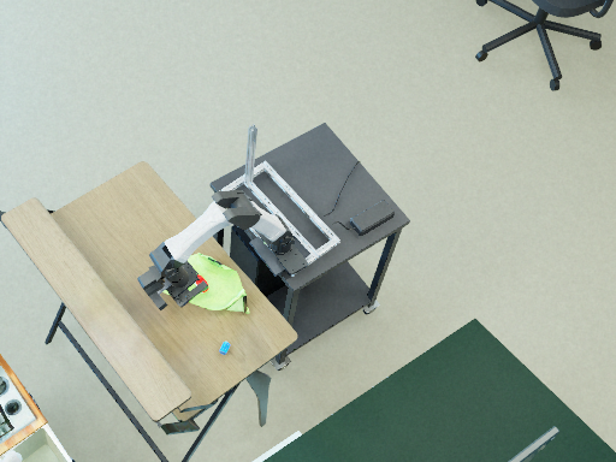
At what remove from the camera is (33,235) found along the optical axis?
263.7cm

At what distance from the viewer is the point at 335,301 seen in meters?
3.41

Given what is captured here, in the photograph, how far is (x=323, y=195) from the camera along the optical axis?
2969 mm

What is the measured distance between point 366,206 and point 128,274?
2.607 feet

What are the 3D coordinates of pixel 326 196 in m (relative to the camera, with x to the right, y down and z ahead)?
(0.061, -0.112, 2.968)

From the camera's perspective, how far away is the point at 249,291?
2.76 metres

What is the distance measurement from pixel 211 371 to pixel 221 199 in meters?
0.53

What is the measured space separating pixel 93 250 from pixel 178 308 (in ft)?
1.07

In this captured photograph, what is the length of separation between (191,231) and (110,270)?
1.462 feet

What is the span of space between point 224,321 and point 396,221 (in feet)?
2.17

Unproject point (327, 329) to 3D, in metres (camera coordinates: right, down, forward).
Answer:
(0.073, 0.362, 3.353)

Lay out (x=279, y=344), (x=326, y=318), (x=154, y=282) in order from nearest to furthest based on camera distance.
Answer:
(x=154, y=282) < (x=279, y=344) < (x=326, y=318)

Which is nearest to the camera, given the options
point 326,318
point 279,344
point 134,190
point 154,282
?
point 154,282

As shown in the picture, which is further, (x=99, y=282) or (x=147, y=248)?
(x=147, y=248)

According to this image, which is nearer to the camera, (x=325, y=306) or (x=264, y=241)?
(x=264, y=241)

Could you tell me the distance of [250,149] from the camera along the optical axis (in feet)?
9.09

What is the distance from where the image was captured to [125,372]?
2.45m

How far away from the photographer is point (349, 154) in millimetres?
3064

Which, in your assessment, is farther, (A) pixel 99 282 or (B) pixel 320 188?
(B) pixel 320 188

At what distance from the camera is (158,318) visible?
268.1cm

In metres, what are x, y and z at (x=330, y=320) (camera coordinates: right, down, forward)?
(0.082, 0.332, 3.368)

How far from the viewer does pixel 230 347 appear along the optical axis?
265.8 cm

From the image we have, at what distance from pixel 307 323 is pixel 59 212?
1.01 meters
